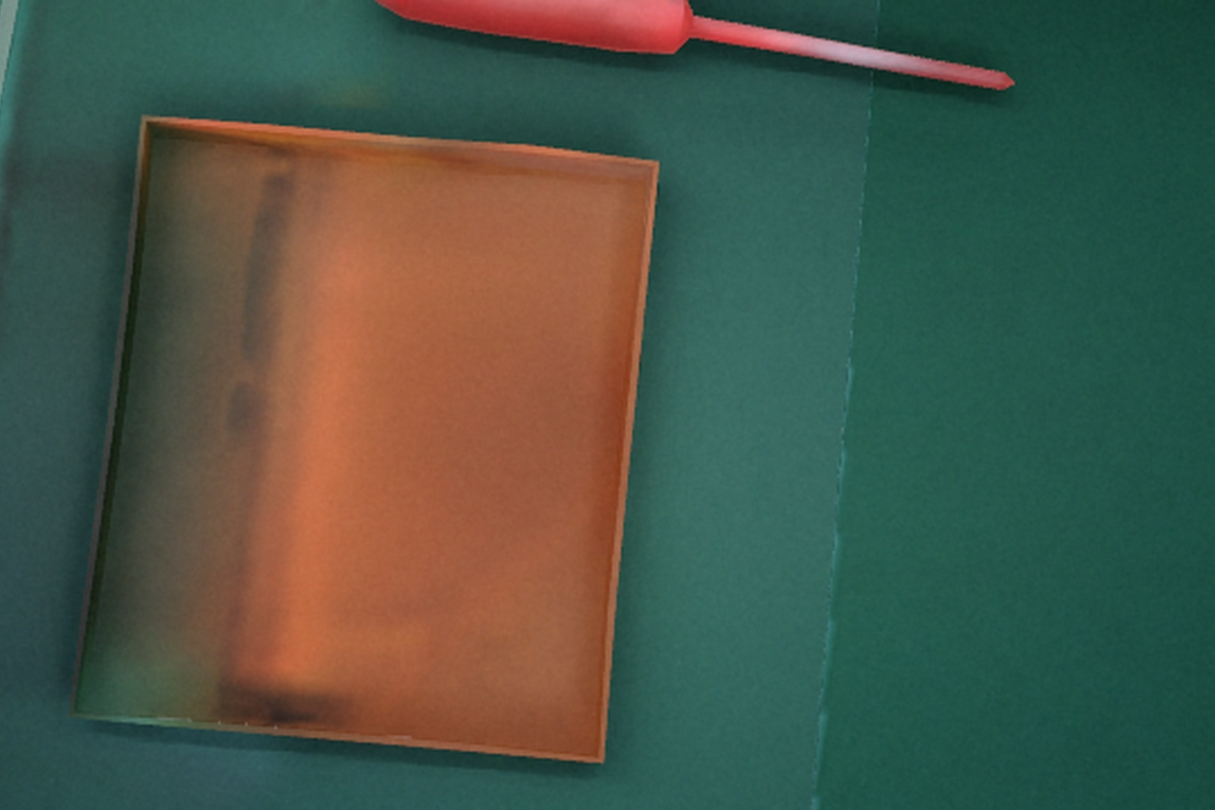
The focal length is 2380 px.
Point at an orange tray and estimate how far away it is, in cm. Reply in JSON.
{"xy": [421, 320], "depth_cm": 69.7}
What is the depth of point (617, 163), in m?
0.68
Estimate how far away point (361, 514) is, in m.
0.69
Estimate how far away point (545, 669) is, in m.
0.69
